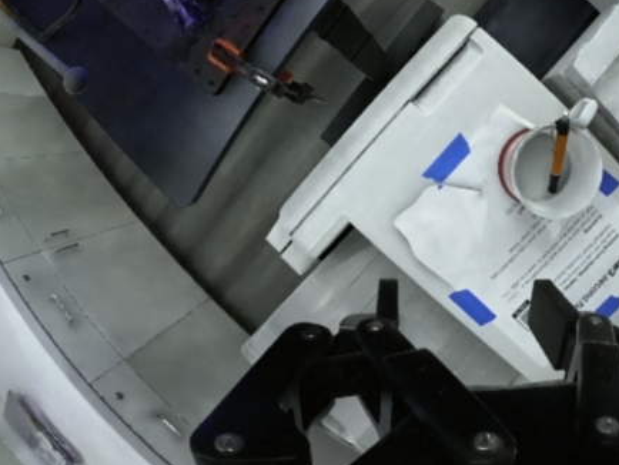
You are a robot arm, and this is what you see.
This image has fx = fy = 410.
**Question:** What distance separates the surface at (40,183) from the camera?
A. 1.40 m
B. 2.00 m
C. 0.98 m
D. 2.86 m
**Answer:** A. 1.40 m

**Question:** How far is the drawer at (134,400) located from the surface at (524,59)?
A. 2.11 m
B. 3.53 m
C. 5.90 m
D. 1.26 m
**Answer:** D. 1.26 m

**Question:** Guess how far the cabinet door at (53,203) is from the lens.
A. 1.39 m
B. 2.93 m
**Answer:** A. 1.39 m

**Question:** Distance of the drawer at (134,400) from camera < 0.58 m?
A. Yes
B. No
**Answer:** B. No

